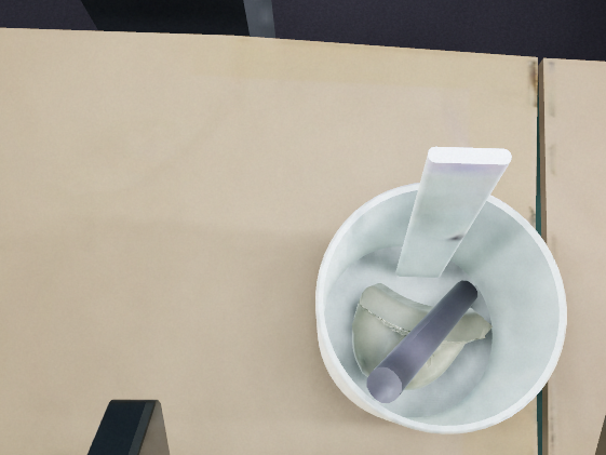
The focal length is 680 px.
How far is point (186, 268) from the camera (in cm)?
30.9
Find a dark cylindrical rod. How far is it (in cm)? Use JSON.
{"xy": [416, 342], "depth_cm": 23.3}
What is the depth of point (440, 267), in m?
0.284
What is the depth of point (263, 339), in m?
0.303
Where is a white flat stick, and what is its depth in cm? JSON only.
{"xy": [443, 225], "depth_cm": 21.8}
